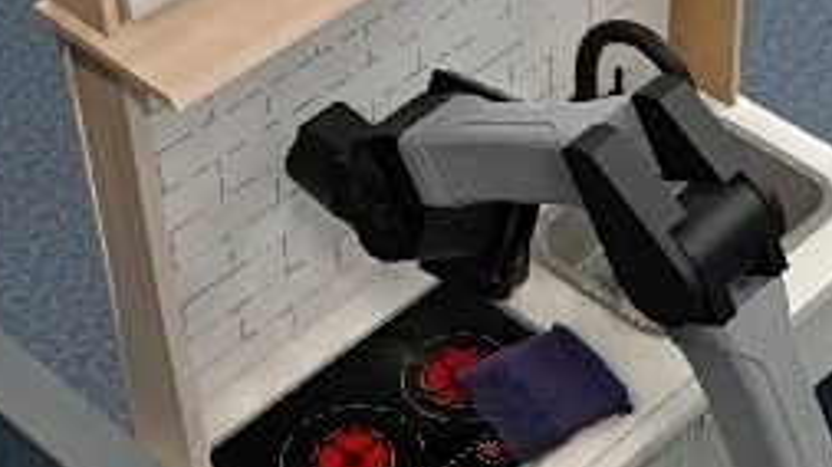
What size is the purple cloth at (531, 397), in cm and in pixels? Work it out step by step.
True span: about 10.5 cm
Edge pixels: (483, 421), (604, 363)
Apparent span = sqrt((604 - 483)^2 + (421 - 363)^2) = 134 px
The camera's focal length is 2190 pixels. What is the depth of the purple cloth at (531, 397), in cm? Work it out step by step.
Depth = focal length * true span / apparent span = 2190 * 10.5 / 134 = 171.6 cm
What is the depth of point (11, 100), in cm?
288.4
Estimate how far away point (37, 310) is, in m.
2.584
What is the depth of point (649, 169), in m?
1.276
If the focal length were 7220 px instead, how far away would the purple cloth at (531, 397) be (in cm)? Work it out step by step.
Depth = focal length * true span / apparent span = 7220 * 10.5 / 134 = 565.7 cm
